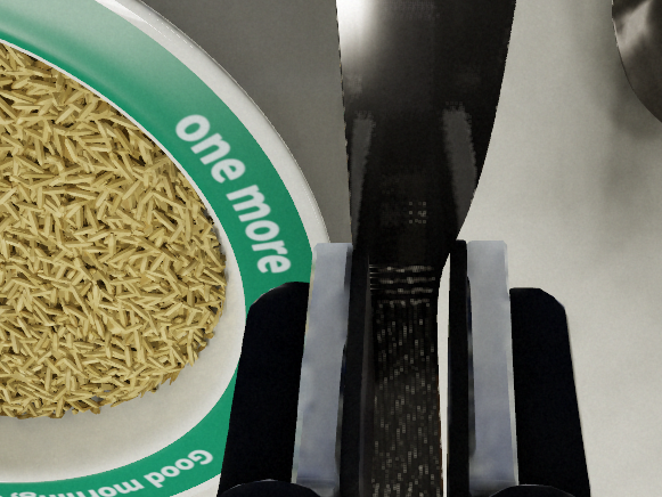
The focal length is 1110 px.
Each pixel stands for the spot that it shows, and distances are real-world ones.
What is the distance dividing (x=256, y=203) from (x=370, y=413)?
92 millimetres

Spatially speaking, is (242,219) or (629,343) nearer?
(242,219)

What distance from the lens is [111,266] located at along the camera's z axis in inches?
9.66

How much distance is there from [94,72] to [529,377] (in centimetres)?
11.2

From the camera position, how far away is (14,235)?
24.6cm

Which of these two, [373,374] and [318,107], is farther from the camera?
[318,107]

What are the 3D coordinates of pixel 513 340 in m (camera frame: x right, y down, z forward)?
(0.020, 0.010, 0.120)

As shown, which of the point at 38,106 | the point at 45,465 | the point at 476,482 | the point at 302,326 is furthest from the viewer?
the point at 45,465

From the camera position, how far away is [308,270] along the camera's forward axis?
8.82 inches

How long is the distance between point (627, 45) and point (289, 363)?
0.141 meters

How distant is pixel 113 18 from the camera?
0.191 meters

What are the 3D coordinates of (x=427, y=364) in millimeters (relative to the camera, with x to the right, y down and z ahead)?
(12, 14, 138)

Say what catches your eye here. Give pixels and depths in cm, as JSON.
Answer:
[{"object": "rice", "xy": [107, 330], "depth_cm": 26.1}]

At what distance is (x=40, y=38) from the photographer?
0.194 m

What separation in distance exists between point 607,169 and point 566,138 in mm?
14

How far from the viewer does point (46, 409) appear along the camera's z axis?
0.920ft

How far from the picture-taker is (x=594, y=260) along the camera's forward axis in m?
0.277

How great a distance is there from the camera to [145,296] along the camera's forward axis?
0.249 meters
